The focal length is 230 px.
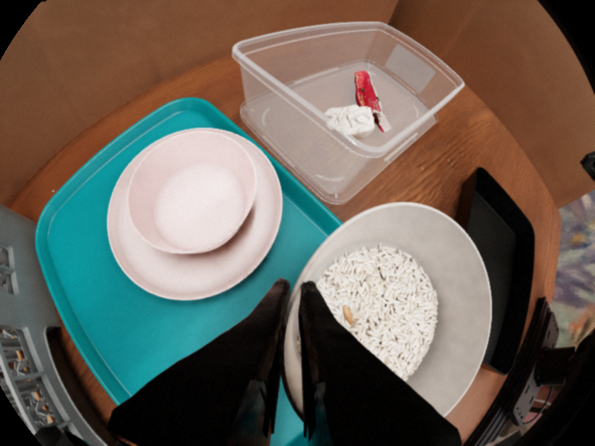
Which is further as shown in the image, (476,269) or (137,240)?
(137,240)

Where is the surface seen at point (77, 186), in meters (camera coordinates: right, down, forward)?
(-0.283, -0.046, 0.203)

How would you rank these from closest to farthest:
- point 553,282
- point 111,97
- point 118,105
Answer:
1. point 111,97
2. point 118,105
3. point 553,282

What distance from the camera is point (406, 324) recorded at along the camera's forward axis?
0.381ft

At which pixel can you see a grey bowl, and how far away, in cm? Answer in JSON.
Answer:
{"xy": [431, 227], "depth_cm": 11.0}

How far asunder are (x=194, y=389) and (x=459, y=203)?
373mm

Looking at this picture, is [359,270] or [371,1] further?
[371,1]

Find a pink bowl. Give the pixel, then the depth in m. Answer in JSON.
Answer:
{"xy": [180, 182], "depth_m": 0.227}

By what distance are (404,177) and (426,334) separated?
0.23m

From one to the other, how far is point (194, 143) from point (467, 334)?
274mm

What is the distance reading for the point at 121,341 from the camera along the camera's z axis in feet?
0.54

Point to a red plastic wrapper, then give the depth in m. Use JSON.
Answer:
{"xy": [362, 81], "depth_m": 0.312}

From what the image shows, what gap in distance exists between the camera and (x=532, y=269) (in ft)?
0.77

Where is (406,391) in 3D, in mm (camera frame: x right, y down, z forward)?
(20, 31, 31)

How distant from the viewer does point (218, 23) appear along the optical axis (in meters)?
0.26

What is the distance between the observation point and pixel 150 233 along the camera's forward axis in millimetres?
180

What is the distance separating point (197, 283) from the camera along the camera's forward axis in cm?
19.9

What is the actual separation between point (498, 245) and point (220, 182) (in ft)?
1.40

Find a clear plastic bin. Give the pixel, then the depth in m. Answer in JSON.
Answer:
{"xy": [320, 60], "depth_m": 0.284}

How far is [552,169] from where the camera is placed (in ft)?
1.23

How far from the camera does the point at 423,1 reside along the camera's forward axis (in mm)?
390
